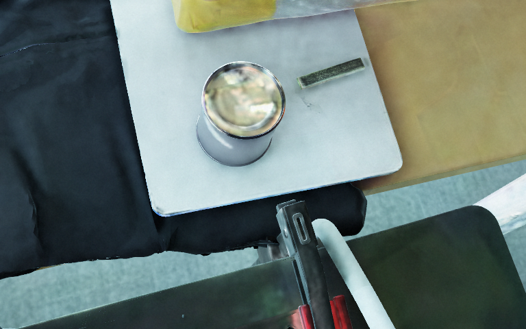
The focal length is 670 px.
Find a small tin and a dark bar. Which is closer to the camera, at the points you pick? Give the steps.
Small tin: at (248, 95), depth ≈ 46.6 cm
Dark bar: at (337, 71), depth ≈ 53.7 cm
Comparison: 46.6 < 53.7
Closer: small tin
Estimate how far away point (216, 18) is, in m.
0.509
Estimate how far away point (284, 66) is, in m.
0.536
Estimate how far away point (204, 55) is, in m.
0.527
